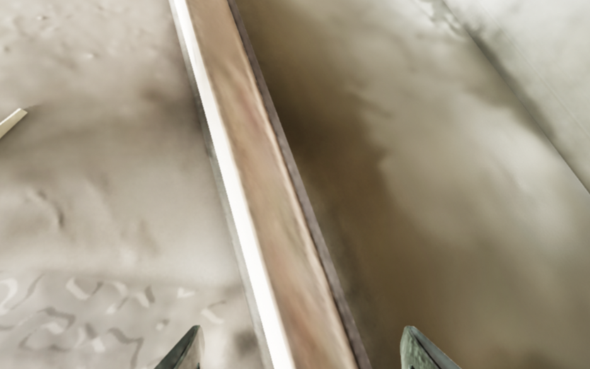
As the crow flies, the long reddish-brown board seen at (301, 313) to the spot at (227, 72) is 171mm.
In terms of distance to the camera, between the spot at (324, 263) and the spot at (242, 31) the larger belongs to the spot at (242, 31).
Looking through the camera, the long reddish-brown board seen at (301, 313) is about 134mm away.
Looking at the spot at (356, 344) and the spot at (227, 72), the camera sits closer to the spot at (356, 344).
